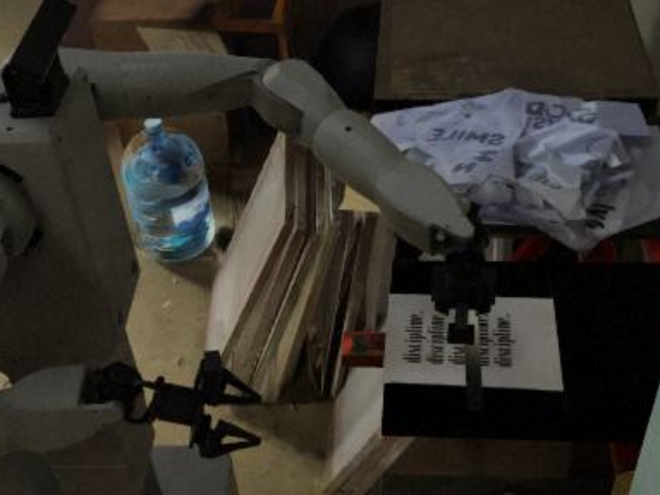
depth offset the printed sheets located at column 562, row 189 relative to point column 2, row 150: 0.56 metres
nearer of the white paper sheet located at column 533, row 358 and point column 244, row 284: the white paper sheet located at column 533, row 358
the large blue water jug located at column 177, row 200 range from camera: 2.95 metres
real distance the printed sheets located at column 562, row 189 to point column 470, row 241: 0.50 metres
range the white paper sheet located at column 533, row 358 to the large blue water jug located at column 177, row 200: 1.64 metres
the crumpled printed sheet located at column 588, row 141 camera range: 1.94 metres
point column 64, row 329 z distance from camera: 1.48 metres
